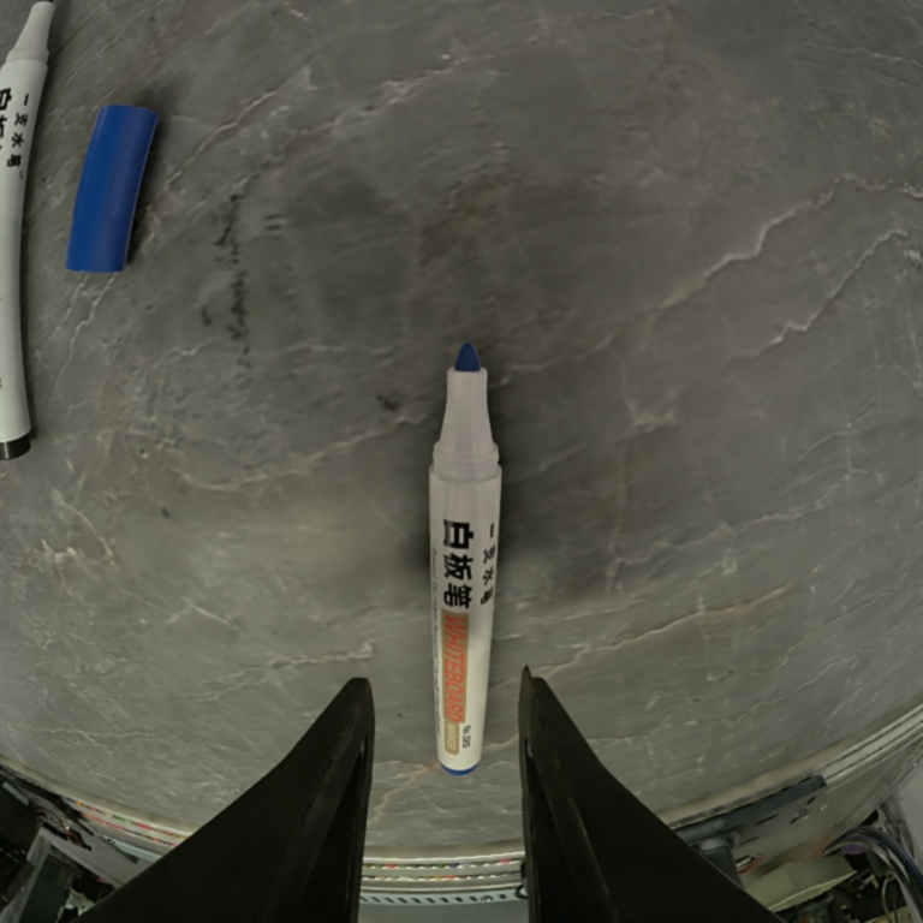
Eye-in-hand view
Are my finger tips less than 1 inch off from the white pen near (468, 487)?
no
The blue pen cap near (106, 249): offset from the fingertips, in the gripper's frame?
2.6 inches to the left; 3.8 inches up; 0.6 inches forward
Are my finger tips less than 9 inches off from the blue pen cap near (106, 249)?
yes
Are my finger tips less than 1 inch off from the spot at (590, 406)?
no
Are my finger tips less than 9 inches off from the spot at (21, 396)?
yes
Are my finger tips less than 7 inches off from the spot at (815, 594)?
yes
